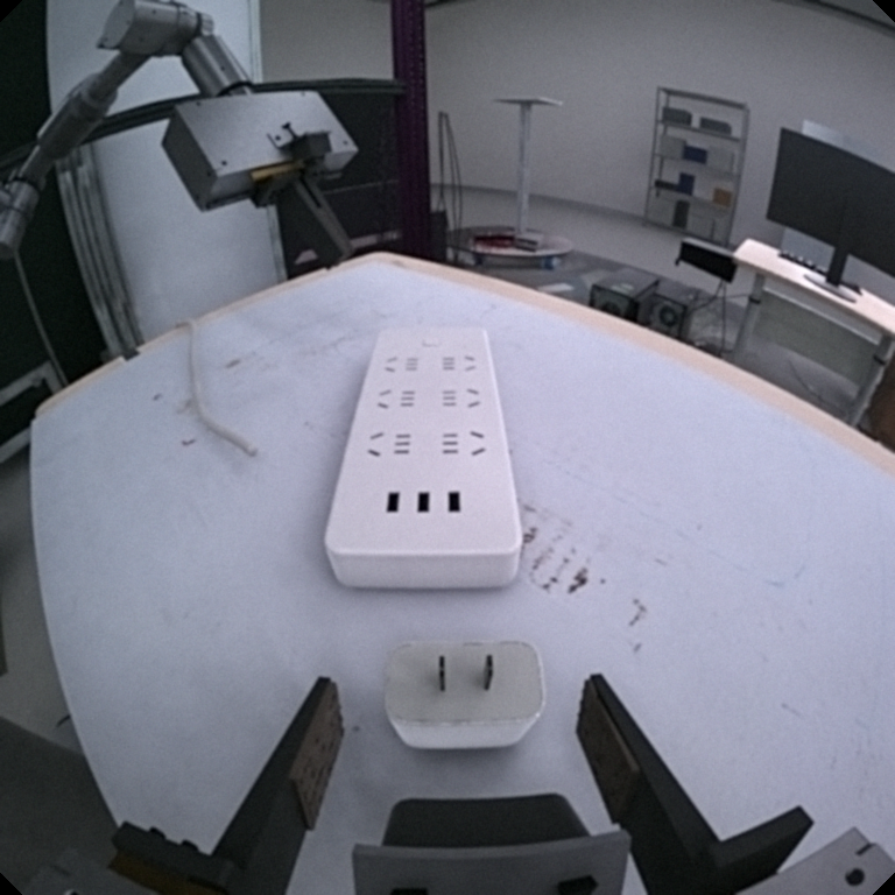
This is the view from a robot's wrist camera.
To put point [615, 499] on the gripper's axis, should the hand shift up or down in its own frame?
In the gripper's frame, pointing straight at point [615, 499] requires the gripper to move up.
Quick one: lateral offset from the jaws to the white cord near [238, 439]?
0.138 m to the left, more or less.
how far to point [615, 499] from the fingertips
That's about 0.155 m.
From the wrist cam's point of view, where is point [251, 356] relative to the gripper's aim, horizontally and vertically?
Adjust 0.191 m to the left and 0.157 m up.
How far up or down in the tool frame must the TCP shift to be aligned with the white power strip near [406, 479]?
The up/down move of the end effector in its own frame that lines it up with the white power strip near [406, 479] is 0.066 m up.
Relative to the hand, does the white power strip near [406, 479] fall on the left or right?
I'd say left.
